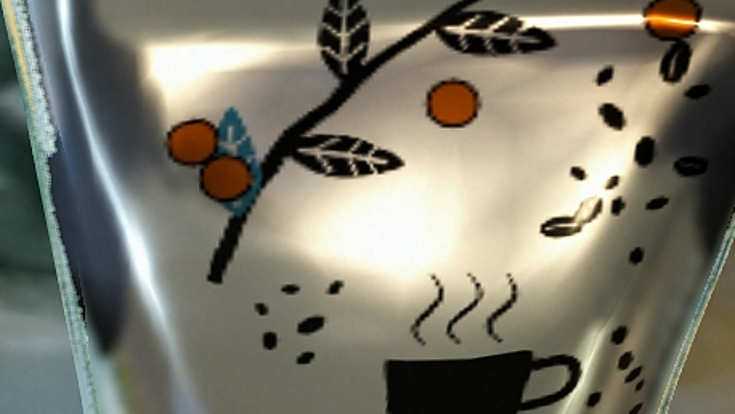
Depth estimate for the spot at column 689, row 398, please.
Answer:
22.9 centimetres.
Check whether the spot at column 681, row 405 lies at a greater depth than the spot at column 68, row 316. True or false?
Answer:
True.
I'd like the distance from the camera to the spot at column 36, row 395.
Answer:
21.9 centimetres.
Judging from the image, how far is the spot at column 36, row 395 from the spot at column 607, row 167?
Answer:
10.5 centimetres.
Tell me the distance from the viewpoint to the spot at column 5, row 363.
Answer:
21.6 centimetres.
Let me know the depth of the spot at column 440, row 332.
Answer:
14.4 centimetres.
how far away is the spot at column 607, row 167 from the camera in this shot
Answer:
13.7 centimetres.
